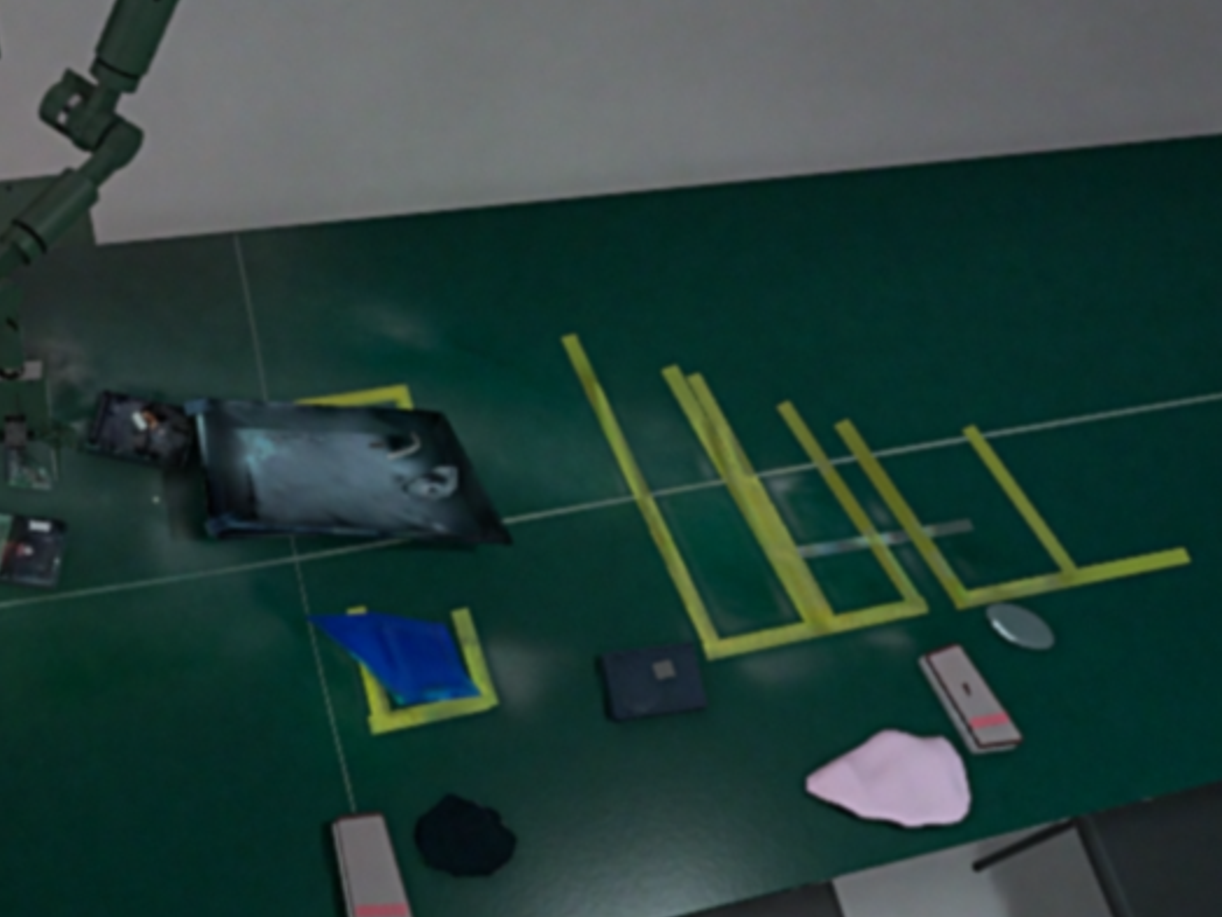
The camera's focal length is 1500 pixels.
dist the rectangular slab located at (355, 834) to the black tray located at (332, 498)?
The distance is about 0.49 meters.
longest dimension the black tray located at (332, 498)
It measures roughly 0.41 meters.
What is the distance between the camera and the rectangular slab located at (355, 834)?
2.04 meters from the camera.
